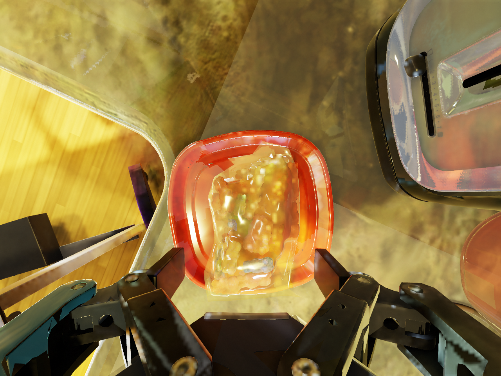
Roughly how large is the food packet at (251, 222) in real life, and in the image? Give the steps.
Physical size ≈ 13.2 cm
Endpoints: (250, 154), (253, 299)
Size in the image = √((253 - 250)² + (299 - 154)²) = 145 px
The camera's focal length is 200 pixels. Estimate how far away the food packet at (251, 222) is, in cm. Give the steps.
Distance from the camera = focal length × physical size / size in the image = 200 × 13.2 / 145 = 18.2 cm
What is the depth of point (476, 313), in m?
0.201
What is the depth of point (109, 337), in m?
0.079
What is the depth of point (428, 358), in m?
0.074
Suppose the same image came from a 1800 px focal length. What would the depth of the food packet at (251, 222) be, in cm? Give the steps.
Distance from the camera = focal length × physical size / size in the image = 1800 × 13.2 / 145 = 163.9 cm
